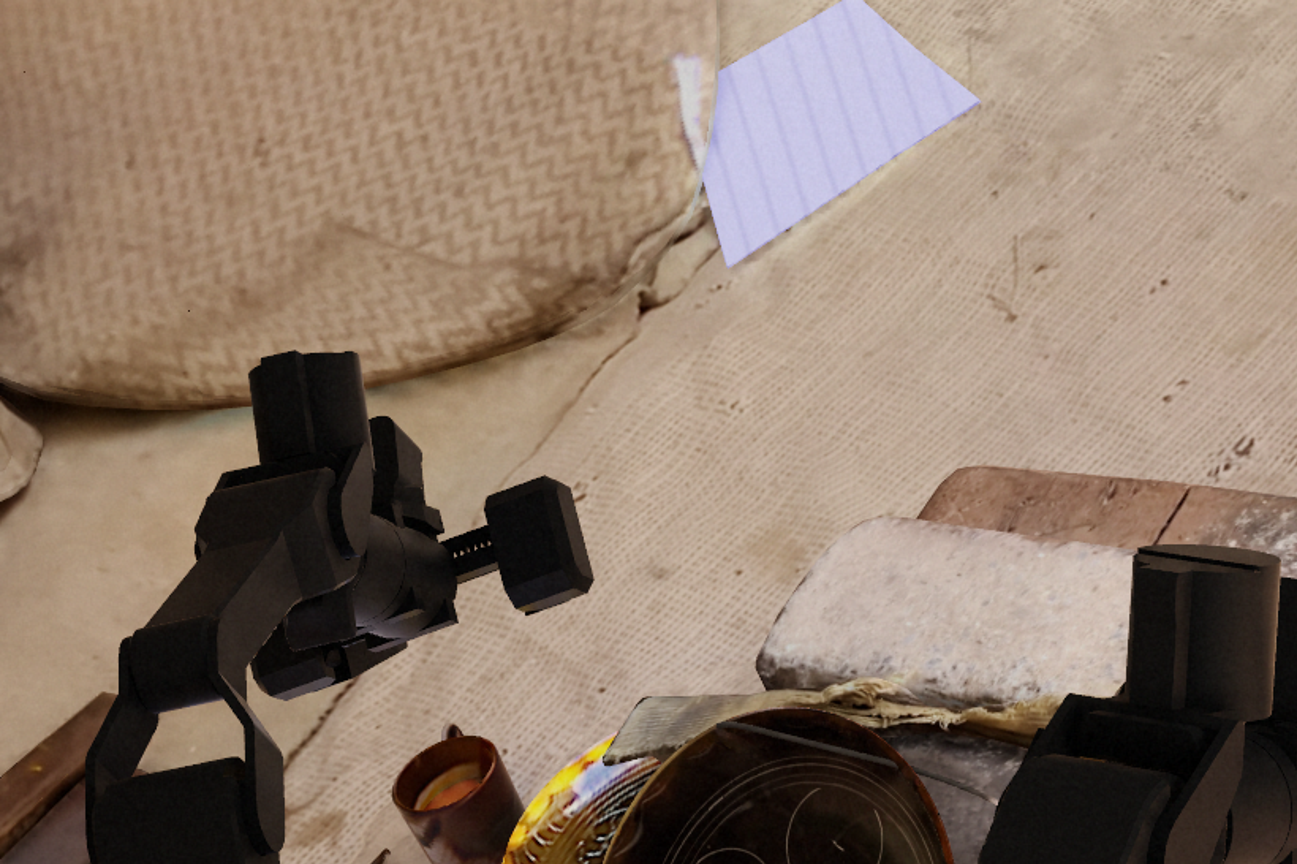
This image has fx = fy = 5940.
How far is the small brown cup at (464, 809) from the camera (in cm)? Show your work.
Actual span ≈ 6.1 cm
Endpoints: (416, 839), (512, 780)
Span in the image = √((512 - 416)² + (839 - 780)²) = 113 px
Depth = focal length × actual span / span in the image = 5940 × 6.1 / 113 = 320.7 cm
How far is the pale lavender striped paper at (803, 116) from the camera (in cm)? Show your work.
Actual span ≈ 15.6 cm
Endpoints: (703, 183), (912, 46)
Span in the image = √((912 - 703)² + (183 - 46)²) = 250 px
Depth = focal length × actual span / span in the image = 5940 × 15.6 / 250 = 370.7 cm
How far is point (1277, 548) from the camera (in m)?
2.811
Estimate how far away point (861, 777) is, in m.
2.648
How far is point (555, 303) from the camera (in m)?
3.616
